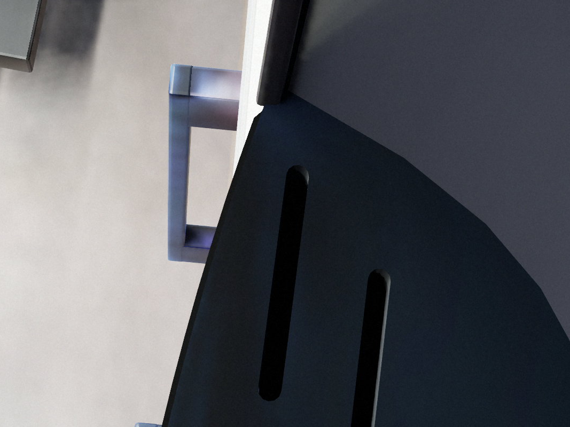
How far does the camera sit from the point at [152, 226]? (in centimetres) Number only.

122.1

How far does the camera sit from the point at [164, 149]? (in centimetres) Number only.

123.8

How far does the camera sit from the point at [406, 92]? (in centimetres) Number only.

27.1

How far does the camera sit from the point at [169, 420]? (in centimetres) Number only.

28.6

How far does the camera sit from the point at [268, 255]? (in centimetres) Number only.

29.6

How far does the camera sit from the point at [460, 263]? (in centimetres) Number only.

29.8

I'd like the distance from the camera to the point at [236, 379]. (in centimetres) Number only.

28.9

